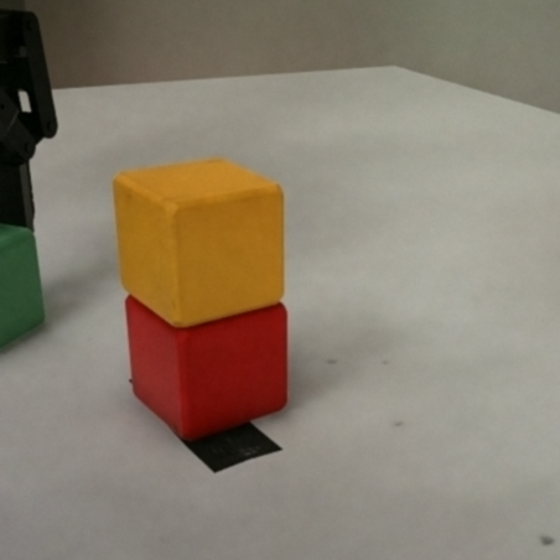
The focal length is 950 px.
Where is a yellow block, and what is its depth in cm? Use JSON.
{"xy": [175, 221], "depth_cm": 32.6}
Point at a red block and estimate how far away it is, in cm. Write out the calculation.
Pixel: (243, 367)
Edges: (130, 367), (287, 367)
Size in pixels = 287 - 130 = 157 px
Physical size ~ 6.5 cm
Depth = focal length * physical size / size in pixels = 950 * 6.5 / 157 = 39.3 cm
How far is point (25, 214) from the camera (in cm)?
45.4
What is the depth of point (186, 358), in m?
0.349
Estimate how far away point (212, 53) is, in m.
1.570
